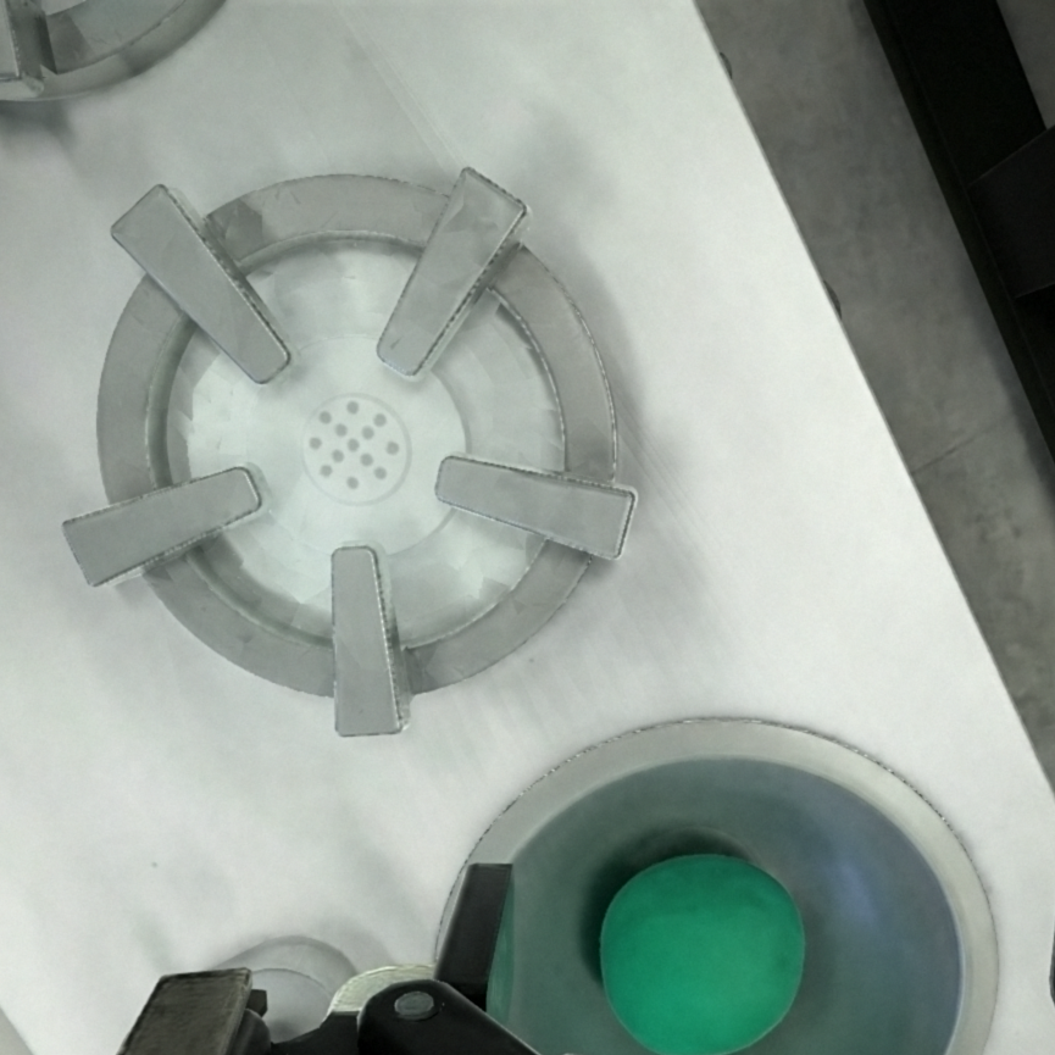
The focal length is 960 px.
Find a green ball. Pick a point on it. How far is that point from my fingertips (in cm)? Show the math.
Where the fingertips would meet: pixel (766, 889), depth: about 16.4 cm
Green ball: pixel (734, 977), depth: about 28.7 cm
Forward = object depth - fingertip depth = 28.7 - 16.4 = 12.3 cm
Right of the fingertips: about 1.2 cm
Down from the fingertips: about 6.0 cm
Distance = sqrt(forward^2 + right^2 + down^2) = sqrt(12.3^2 + 1.2^2 + 6.0^2) = 13.7 cm
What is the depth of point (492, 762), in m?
0.271
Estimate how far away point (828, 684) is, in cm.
26.7
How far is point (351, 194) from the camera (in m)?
0.231
